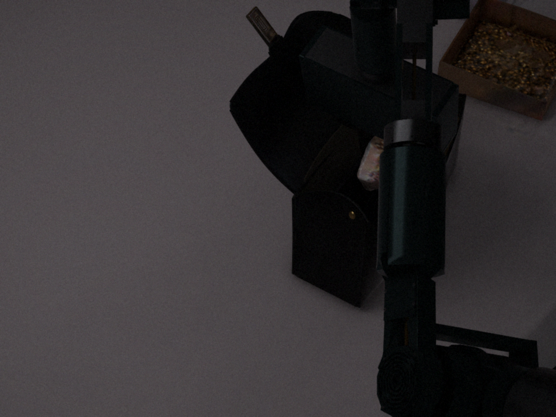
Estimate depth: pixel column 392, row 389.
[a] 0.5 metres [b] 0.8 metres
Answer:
b
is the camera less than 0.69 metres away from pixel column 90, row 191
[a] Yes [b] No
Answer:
b
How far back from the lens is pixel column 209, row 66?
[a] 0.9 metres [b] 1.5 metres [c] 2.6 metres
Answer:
b
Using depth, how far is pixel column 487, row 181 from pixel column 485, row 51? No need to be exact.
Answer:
0.2 metres
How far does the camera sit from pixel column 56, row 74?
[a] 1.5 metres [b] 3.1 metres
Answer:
a
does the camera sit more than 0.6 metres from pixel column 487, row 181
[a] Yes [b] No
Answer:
a
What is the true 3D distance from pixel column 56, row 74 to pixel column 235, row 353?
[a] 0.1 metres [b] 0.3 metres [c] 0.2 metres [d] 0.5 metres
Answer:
d
